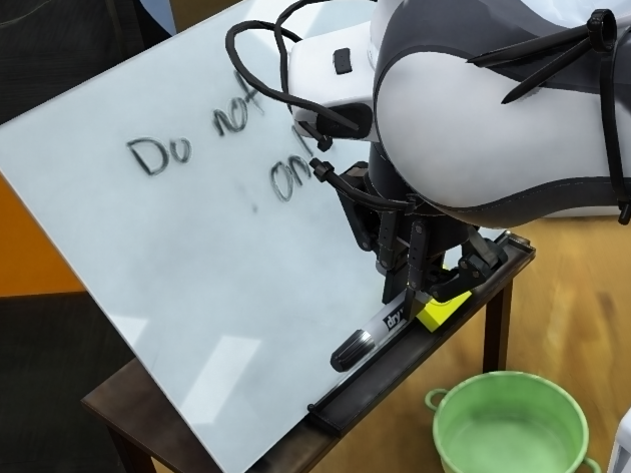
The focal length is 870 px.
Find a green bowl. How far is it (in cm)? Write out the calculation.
Location: (511, 457)
Opposite edges: (441, 462), (584, 416)
Size in the image = √((584 − 441)² + (462 − 416)²) = 150 px
Real size ≈ 15.6 cm
Depth = focal length × real size / size in the image = 870 × 15.6 / 150 = 90.5 cm
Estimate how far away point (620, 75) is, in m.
0.287
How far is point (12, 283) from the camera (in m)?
2.243
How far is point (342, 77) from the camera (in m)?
0.477
